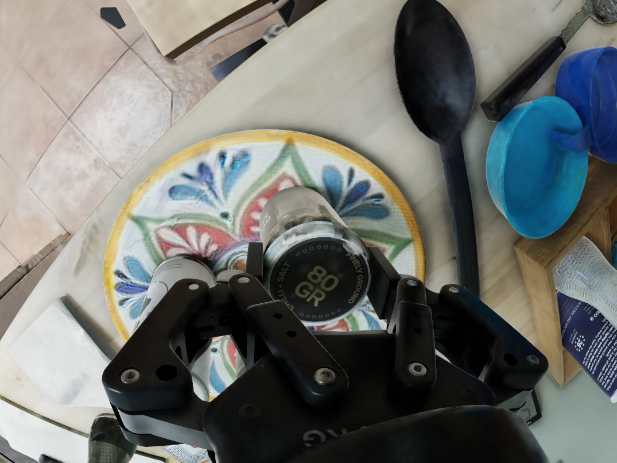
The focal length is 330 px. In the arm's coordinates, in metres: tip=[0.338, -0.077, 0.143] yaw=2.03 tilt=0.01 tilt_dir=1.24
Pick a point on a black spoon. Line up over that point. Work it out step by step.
Black spoon: at (431, 66)
Where the gripper would land: (298, 220)
Error right in the image: about 0.089 m
Error up in the image: about 0.121 m
Image right, in the arm's axes = (cos(yaw), sin(yaw)) = (cos(2.03), sin(2.03)) = (-0.443, 0.896)
Image up, in the arm's axes = (-sin(yaw), cos(yaw)) = (-0.896, -0.443)
Move = error right * image right + error up * image up = 0.089 * (-0.443, 0.896) + 0.121 * (-0.896, -0.443) = (-0.148, 0.026) m
Goal = tip + move = (0.338, -0.077) + (-0.148, 0.026) = (0.190, -0.051) m
Length of the move = sqrt((-0.148)^2 + 0.026^2) = 0.150 m
Already lined up (within 0.02 m)? 0.150 >= 0.02, so no
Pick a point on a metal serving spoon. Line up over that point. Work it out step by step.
Metal serving spoon: at (546, 53)
Where the gripper would land: (298, 220)
Error right in the image: about 0.198 m
Error up in the image: about 0.163 m
Image right, in the arm's axes = (cos(yaw), sin(yaw)) = (cos(2.03), sin(2.03)) = (-0.443, 0.896)
Image up, in the arm's axes = (-sin(yaw), cos(yaw)) = (-0.896, -0.443)
Move = error right * image right + error up * image up = 0.198 * (-0.443, 0.896) + 0.163 * (-0.896, -0.443) = (-0.234, 0.105) m
Goal = tip + move = (0.338, -0.077) + (-0.234, 0.105) = (0.104, 0.028) m
Length of the move = sqrt((-0.234)^2 + 0.105^2) = 0.256 m
Already lined up (within 0.02 m)? 0.256 >= 0.02, so no
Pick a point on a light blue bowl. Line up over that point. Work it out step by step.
Light blue bowl: at (516, 149)
Where the gripper would land: (298, 220)
Error right in the image: about 0.186 m
Error up in the image: about 0.074 m
Image right, in the arm's axes = (cos(yaw), sin(yaw)) = (cos(2.03), sin(2.03)) = (-0.443, 0.896)
Image up, in the arm's axes = (-sin(yaw), cos(yaw)) = (-0.896, -0.443)
Move = error right * image right + error up * image up = 0.186 * (-0.443, 0.896) + 0.074 * (-0.896, -0.443) = (-0.149, 0.134) m
Goal = tip + move = (0.338, -0.077) + (-0.149, 0.134) = (0.189, 0.057) m
Length of the move = sqrt((-0.149)^2 + 0.134^2) = 0.200 m
Already lined up (within 0.02 m)? 0.200 >= 0.02, so no
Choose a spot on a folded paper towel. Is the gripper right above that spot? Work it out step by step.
Folded paper towel: at (62, 370)
Where the gripper would land: (298, 220)
Error right in the image: about -0.236 m
Error up in the image: about -0.182 m
Image right, in the arm's axes = (cos(yaw), sin(yaw)) = (cos(2.03), sin(2.03)) = (-0.443, 0.896)
Image up, in the arm's axes = (-sin(yaw), cos(yaw)) = (-0.896, -0.443)
Move = error right * image right + error up * image up = -0.236 * (-0.443, 0.896) + (-0.182) * (-0.896, -0.443) = (0.268, -0.131) m
Goal = tip + move = (0.338, -0.077) + (0.268, -0.131) = (0.606, -0.208) m
Length of the move = sqrt(0.268^2 + (-0.131)^2) = 0.298 m
Lined up (within 0.02 m)? 0.298 >= 0.02, so no
